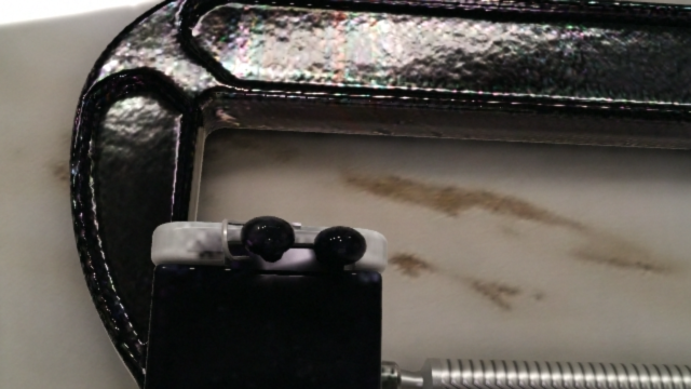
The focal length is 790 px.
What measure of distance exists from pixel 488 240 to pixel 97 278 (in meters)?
0.116

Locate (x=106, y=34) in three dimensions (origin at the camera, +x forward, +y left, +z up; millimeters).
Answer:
(258, 78, 52)

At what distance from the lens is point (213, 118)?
0.784 feet

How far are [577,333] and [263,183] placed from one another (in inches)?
4.15

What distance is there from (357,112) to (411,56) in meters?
0.026

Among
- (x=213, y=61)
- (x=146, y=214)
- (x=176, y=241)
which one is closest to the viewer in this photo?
(x=176, y=241)

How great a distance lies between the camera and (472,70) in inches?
9.67

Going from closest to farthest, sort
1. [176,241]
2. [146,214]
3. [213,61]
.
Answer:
[176,241] < [146,214] < [213,61]

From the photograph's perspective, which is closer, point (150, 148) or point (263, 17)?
point (150, 148)

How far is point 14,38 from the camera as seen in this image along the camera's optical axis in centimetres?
25.5

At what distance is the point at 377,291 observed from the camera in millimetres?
150

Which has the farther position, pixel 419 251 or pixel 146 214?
pixel 419 251

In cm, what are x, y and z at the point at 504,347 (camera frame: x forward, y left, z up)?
(23.4, -4.7, -4.5)

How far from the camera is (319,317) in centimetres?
14.8

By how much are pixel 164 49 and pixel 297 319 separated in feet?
0.389

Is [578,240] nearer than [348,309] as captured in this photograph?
No

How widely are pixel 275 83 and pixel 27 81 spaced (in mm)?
81

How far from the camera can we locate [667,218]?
9.88 inches

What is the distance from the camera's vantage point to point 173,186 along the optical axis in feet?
0.728

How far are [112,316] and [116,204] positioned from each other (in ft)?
0.108

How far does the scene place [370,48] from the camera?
0.806 feet

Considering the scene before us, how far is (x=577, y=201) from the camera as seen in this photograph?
251 millimetres

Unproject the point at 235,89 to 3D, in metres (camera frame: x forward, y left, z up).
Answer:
(0.231, 0.032, 0.031)
